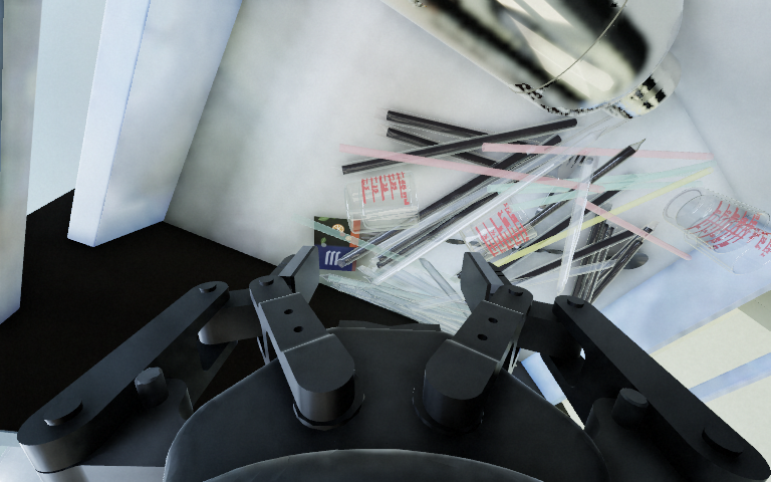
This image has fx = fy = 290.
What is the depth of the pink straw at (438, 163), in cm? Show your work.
Physical size ≈ 14.0 cm
Edge pixels: (339, 147), (524, 177)
Size in the image = √((524 - 339)² + (177 - 147)²) = 187 px
Depth = focal length · physical size / size in the image = 290 · 14.0 / 187 = 21.7 cm
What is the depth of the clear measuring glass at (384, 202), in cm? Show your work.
Physical size ≈ 5.2 cm
Edge pixels: (345, 207), (417, 198)
Size in the image = √((417 - 345)² + (207 - 198)²) = 73 px
Depth = focal length · physical size / size in the image = 290 · 5.2 / 73 = 20.7 cm
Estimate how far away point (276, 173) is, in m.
0.221
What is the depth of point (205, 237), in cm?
24.7
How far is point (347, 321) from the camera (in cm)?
8.8
